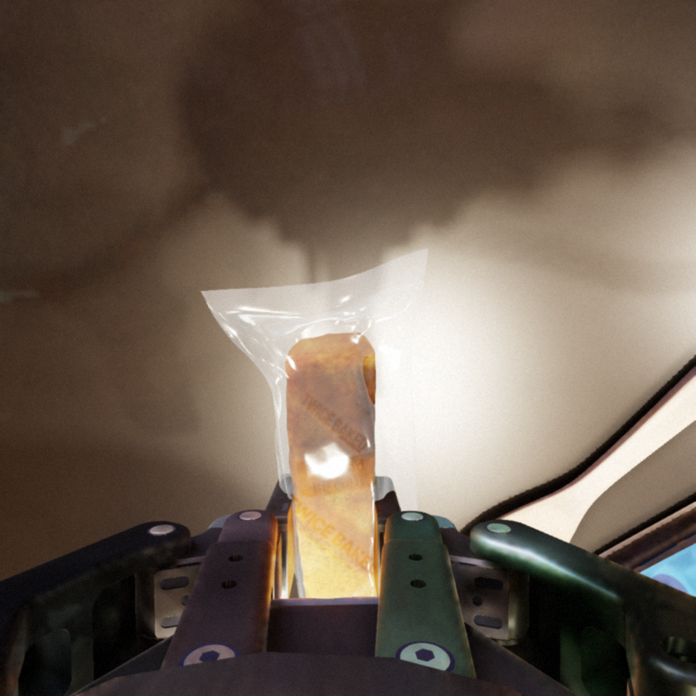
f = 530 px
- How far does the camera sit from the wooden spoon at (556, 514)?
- I'd estimate 28.0cm.
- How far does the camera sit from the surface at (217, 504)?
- I'd estimate 30.2cm.
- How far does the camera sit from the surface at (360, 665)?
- I'd estimate 3.2cm.
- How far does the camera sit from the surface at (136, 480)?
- I'd estimate 30.1cm.
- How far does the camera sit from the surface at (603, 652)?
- I'd estimate 9.4cm.
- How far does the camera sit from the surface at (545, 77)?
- I'd estimate 22.0cm.
